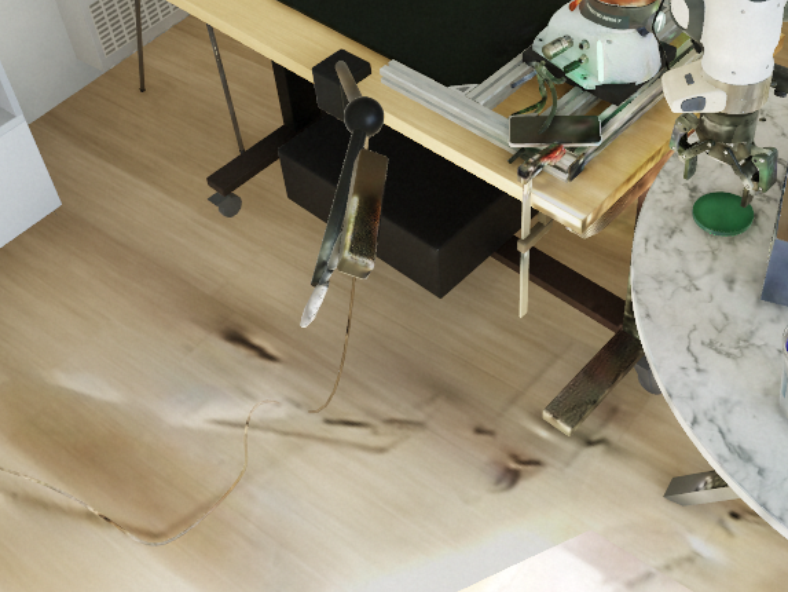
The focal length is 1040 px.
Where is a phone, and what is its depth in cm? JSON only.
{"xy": [523, 131], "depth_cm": 169.1}
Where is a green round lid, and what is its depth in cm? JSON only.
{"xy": [710, 208], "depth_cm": 154.3}
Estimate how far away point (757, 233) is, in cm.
150.9
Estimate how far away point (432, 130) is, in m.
1.777
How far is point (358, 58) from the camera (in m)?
1.897
